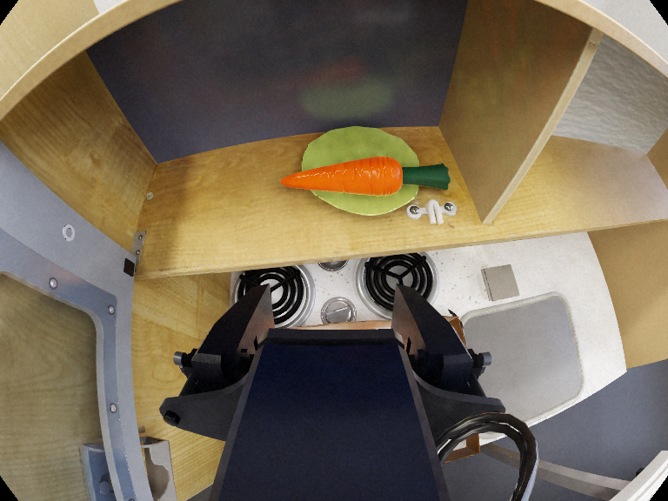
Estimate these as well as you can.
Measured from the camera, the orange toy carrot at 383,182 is 18.5 centimetres away.
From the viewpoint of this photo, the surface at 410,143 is 23.9 centimetres away.
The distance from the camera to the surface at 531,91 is 10.8 centimetres.
